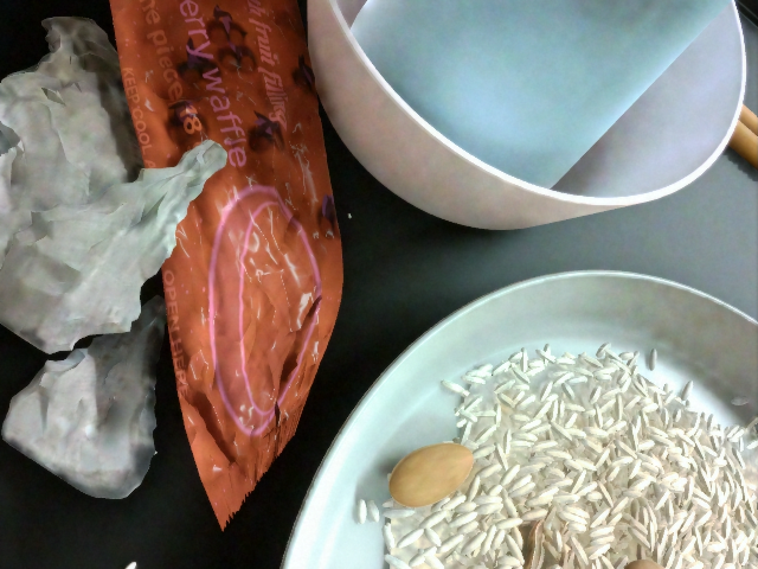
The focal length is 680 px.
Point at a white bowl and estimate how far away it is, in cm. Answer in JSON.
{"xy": [669, 308], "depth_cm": 18.7}
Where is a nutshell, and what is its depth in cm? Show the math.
Position in the image: (443, 470)
Edge pixels: (390, 493), (472, 452)
Size in pixels = sqrt((472 - 390)^2 + (493 - 452)^2) = 92 px
True size ≈ 2.2 cm
Depth = focal length * true size / size in pixels = 680 * 2.2 / 92 = 16.3 cm
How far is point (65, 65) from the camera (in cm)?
14.6
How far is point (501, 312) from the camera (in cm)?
16.9
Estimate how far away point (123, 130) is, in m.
0.147
